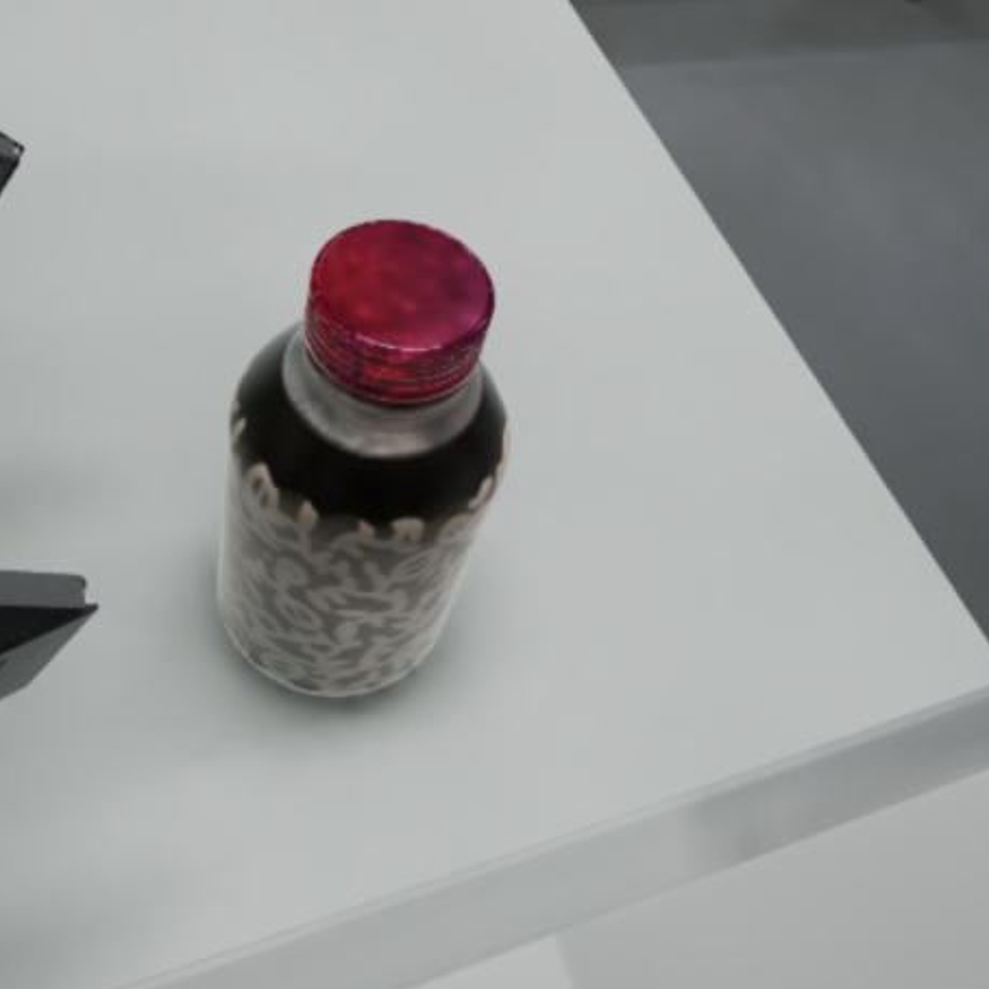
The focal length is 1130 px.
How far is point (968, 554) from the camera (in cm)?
137.7
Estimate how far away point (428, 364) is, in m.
0.217
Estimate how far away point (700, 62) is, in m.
1.953
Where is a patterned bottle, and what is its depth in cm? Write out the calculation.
Position in the image: (301, 595)
Edges: (224, 487), (474, 545)
Size in the image = √((474 − 224)² + (545 − 487)²) = 257 px
Physical size ≈ 5.9 cm
Depth = focal length × physical size / size in the image = 1130 × 5.9 / 257 = 25.9 cm
